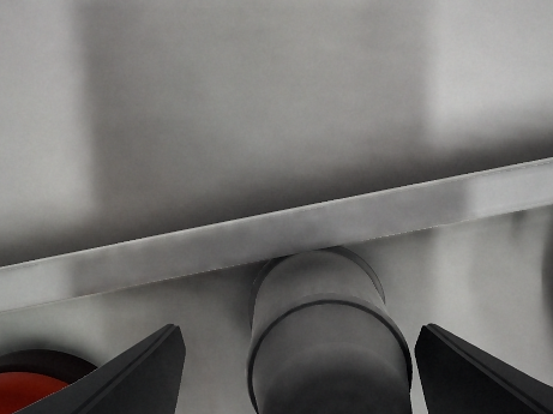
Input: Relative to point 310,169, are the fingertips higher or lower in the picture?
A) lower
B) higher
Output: A) lower
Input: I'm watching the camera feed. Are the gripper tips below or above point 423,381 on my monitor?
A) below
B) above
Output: B) above
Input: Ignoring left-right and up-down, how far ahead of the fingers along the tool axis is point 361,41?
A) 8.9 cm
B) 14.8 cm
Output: A) 8.9 cm
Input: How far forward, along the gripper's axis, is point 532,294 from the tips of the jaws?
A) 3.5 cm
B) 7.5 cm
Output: A) 3.5 cm
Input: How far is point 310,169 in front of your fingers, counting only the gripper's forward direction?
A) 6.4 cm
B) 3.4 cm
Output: A) 6.4 cm
